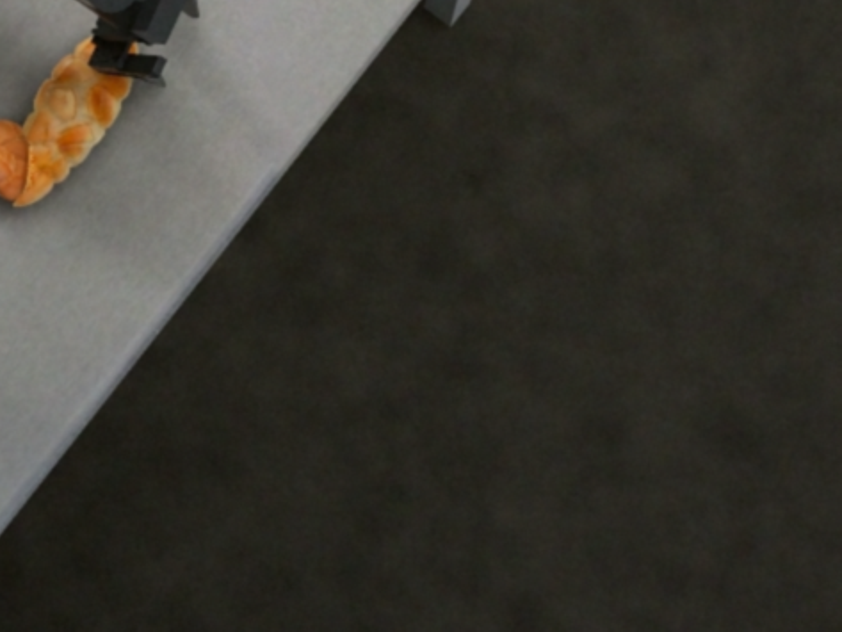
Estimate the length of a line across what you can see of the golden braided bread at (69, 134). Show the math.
True size ≈ 6.9 cm
Endpoints: (34, 108), (90, 150)
Size in the image = √((90 − 34)² + (150 − 108)²) = 70 px
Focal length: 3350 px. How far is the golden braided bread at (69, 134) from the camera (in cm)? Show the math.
Distance from the camera = focal length × true size ÷ size in the image = 3350 × 6.9 ÷ 70 = 330.2 cm
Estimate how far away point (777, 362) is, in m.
4.007
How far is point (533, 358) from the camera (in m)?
4.002
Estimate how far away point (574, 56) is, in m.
4.106
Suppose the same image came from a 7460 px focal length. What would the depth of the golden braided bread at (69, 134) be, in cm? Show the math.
Distance from the camera = focal length × true size ÷ size in the image = 7460 × 6.9 ÷ 70 = 735.3 cm
